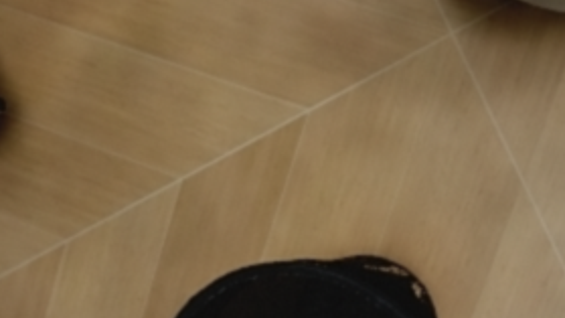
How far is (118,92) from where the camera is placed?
708 millimetres

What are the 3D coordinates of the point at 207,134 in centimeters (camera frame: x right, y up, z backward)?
(-8.6, 2.6, -65.1)

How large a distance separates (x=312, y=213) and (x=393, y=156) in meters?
0.13

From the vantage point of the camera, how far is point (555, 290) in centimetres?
45.7

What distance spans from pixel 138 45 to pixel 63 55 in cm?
11.5

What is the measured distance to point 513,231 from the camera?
0.48 metres

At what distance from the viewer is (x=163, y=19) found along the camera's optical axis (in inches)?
27.12

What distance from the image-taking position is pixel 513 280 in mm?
478

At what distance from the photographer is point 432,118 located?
535 millimetres

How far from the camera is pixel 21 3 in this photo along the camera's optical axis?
2.549 ft

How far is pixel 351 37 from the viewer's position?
0.58 m

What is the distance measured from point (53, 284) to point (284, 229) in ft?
1.18

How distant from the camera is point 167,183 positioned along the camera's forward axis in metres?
0.67

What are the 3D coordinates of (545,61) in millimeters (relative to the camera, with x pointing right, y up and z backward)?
(312, 116, -488)

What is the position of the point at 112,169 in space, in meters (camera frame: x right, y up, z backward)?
(-0.218, -0.022, -0.703)
